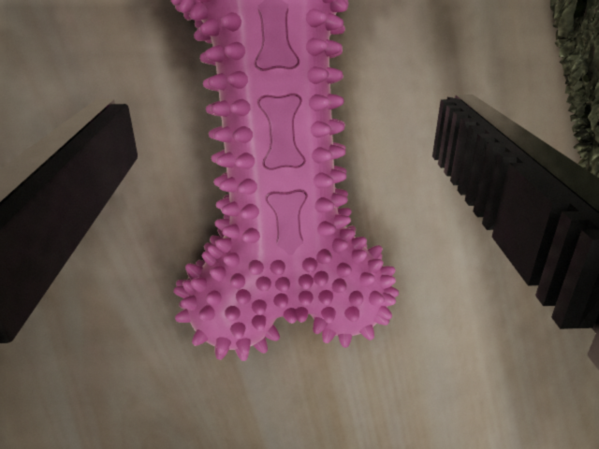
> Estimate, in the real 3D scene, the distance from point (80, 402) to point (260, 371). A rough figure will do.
Best guess: 6 cm.
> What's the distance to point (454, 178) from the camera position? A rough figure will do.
Roughly 9 cm.
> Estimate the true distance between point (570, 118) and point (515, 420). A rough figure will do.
Best guess: 11 cm.
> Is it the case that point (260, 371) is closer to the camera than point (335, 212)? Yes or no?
no
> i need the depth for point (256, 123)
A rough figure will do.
Close to 11 cm.
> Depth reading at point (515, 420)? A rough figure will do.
Maybe 17 cm.
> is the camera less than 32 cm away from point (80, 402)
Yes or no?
yes
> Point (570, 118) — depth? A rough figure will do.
Roughly 15 cm.
